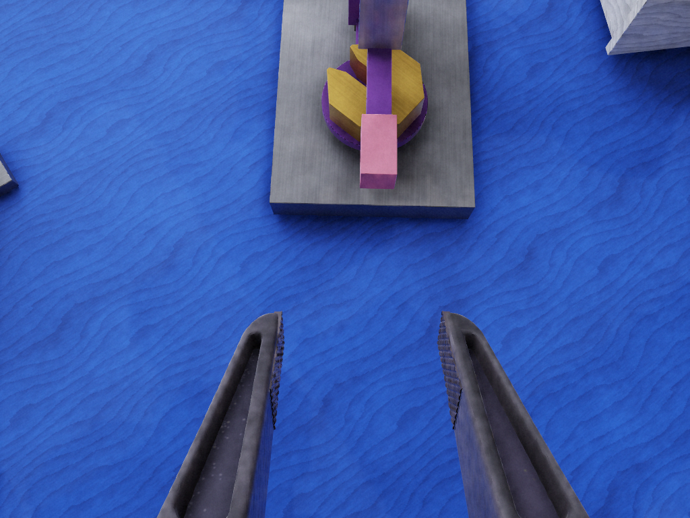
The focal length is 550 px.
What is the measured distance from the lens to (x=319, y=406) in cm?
25.5

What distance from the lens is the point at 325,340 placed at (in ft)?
0.866

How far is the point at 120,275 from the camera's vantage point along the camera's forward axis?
0.273 m

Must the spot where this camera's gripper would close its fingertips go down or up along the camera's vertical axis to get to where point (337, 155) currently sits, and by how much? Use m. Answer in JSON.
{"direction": "up", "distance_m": 0.068}

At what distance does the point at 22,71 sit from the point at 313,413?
249 mm

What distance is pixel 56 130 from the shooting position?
296mm

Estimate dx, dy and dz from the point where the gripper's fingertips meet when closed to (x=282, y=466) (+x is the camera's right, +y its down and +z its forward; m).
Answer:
(-0.035, 0.078, 0.117)

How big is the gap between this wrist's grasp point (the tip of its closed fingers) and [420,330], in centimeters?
13.9

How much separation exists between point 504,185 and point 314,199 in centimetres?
10.2

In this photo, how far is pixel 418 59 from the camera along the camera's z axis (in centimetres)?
28.8

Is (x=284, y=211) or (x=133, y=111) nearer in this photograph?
(x=284, y=211)

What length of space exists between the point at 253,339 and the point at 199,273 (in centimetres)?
15.9

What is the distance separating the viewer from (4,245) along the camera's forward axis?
27.8 cm

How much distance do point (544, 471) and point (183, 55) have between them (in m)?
0.292

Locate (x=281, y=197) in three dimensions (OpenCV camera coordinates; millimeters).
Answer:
(-31, -30, 266)

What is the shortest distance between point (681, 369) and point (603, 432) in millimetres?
50

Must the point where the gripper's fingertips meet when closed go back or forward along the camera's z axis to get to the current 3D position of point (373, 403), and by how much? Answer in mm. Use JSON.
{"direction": "forward", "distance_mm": 125}

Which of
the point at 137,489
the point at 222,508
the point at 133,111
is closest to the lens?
the point at 222,508

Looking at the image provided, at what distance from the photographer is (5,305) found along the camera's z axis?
0.269 meters

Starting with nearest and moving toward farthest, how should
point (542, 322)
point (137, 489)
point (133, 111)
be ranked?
point (137, 489)
point (542, 322)
point (133, 111)

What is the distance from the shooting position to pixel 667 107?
11.81 inches

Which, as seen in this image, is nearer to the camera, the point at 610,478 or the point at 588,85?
the point at 610,478

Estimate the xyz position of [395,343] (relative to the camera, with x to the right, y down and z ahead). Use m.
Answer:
(0.024, 0.041, 0.263)

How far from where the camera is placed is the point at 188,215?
0.926ft

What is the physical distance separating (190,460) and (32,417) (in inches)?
8.03

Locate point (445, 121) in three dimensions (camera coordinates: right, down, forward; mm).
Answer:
(51, -70, 277)

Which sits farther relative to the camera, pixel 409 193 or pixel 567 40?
pixel 567 40
